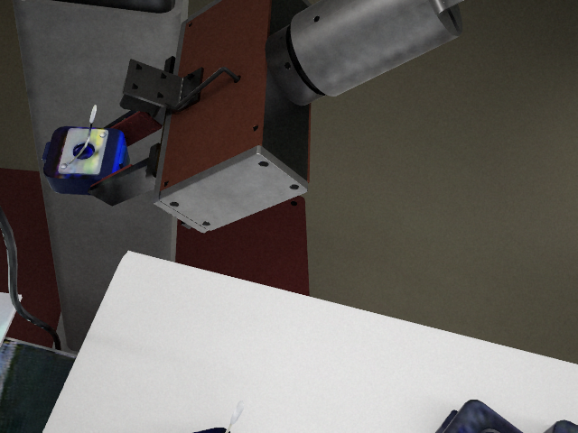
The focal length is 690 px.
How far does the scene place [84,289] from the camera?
0.877 metres

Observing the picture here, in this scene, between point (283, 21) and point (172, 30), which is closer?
point (283, 21)

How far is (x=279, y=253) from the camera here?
117.8 cm

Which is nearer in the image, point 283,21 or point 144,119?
point 283,21

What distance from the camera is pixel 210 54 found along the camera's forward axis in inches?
17.28

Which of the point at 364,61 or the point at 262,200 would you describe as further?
the point at 262,200

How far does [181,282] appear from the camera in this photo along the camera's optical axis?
0.496m

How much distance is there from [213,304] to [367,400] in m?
0.124

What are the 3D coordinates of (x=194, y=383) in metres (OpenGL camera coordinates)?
(-0.060, -0.107, -0.445)

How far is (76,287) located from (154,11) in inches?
16.25

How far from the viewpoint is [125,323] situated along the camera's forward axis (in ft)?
1.532

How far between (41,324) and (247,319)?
0.150 meters

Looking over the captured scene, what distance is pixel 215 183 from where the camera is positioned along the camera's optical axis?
0.386 metres

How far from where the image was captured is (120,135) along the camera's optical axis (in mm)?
501

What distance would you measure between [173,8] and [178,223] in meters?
0.622

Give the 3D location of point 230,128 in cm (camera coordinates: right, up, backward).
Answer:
(-3.3, 4.9, -38.8)

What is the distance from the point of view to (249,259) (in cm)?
116.0

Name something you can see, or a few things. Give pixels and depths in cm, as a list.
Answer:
- black cord (13,299): 41.1 cm
